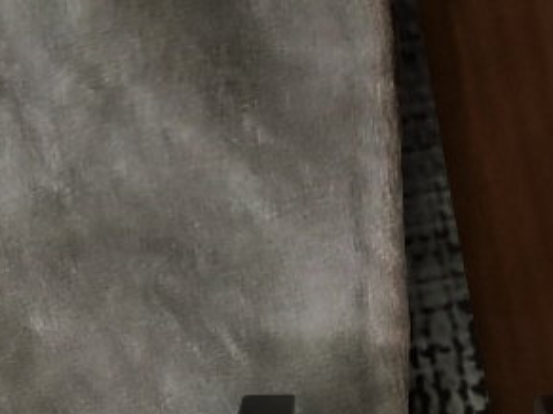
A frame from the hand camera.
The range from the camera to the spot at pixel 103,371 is 8 inches.
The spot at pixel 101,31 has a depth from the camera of 7 inches.
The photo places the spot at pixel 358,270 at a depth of 7 inches.
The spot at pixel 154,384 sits 8 inches from the camera.
